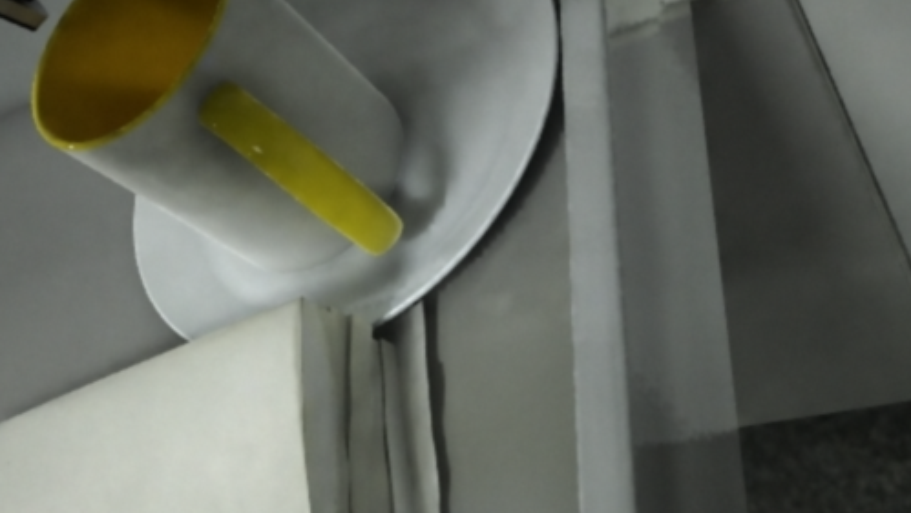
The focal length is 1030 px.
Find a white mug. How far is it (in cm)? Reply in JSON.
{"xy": [261, 141], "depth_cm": 28.5}
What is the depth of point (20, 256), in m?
0.47
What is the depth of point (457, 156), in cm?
35.9
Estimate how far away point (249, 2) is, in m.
0.31
